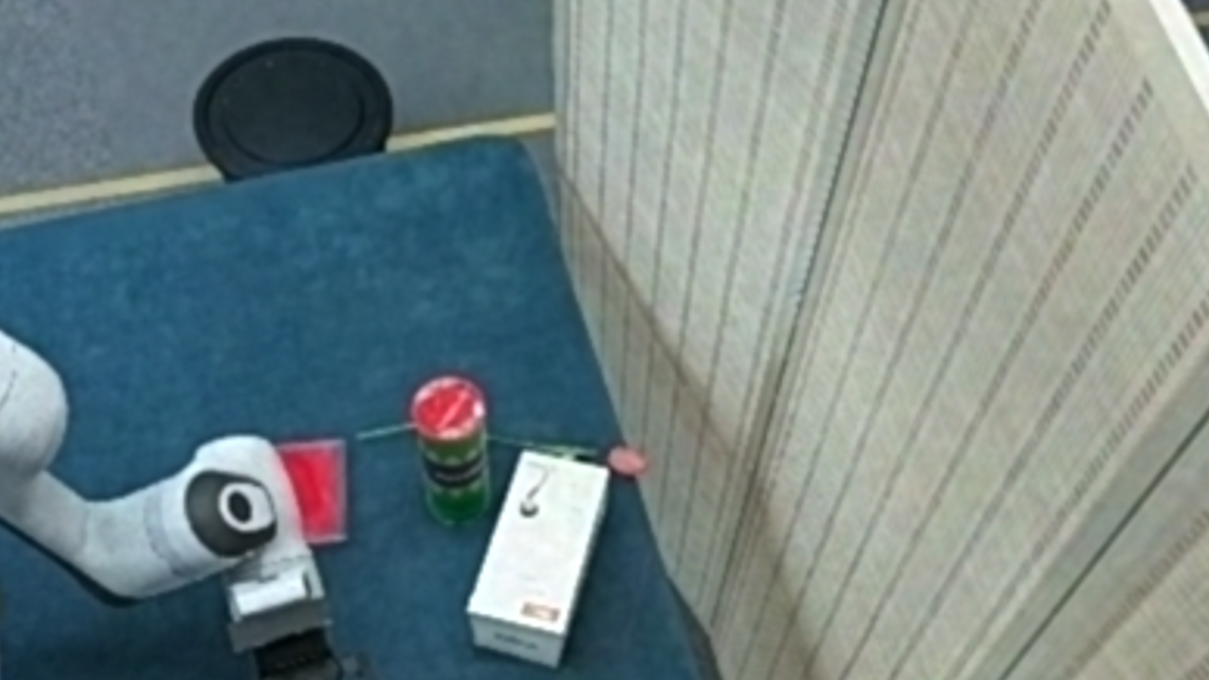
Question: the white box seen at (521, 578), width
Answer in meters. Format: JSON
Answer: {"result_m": 0.11}

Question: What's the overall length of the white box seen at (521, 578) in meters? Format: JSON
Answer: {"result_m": 0.22}

